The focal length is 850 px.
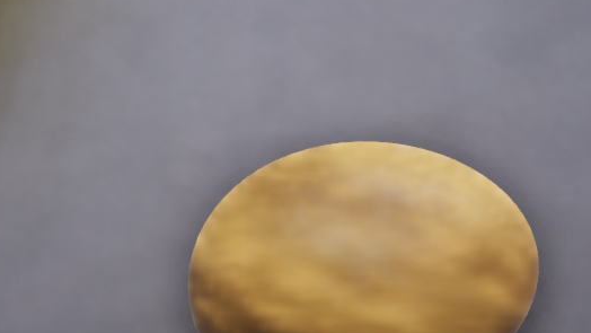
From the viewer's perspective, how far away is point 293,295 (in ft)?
0.393

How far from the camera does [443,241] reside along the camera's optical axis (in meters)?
0.121

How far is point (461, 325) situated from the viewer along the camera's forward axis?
12.1 cm

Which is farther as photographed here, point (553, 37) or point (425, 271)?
point (553, 37)

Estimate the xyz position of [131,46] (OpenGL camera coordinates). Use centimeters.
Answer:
(-3.6, 2.6, -18.9)

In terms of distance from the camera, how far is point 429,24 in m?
0.184

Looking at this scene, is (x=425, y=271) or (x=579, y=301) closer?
(x=425, y=271)

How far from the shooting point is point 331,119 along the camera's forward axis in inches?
6.95

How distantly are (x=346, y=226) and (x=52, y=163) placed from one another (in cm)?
8.3

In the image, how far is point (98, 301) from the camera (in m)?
0.166

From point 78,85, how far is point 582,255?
0.110m

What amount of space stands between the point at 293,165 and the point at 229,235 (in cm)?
1.5

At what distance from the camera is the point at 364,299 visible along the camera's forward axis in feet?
0.388

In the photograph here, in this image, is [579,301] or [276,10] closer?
[579,301]

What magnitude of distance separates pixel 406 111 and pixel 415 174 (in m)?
0.051

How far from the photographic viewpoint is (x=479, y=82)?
17.6 centimetres

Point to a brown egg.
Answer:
(359, 252)

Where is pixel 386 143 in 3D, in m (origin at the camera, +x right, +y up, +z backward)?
(0.015, 0.004, -0.136)
